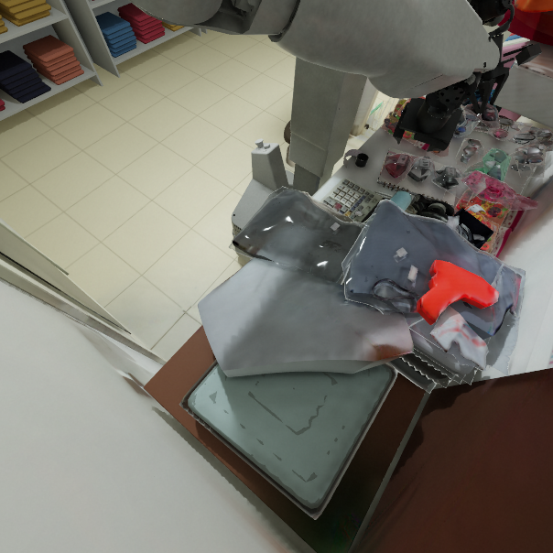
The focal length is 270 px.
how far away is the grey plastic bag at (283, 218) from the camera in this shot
Around 565 millimetres
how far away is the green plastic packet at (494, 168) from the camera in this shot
Around 749 millimetres
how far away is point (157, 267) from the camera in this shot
Around 1676 millimetres
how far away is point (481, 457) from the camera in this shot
Around 299 millimetres
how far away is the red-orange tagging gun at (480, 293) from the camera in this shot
Around 401 millimetres
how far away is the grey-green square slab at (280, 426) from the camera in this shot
Around 416 millimetres
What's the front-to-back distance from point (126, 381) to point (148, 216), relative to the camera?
Around 1313 millimetres
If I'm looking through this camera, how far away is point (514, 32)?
Around 901 millimetres
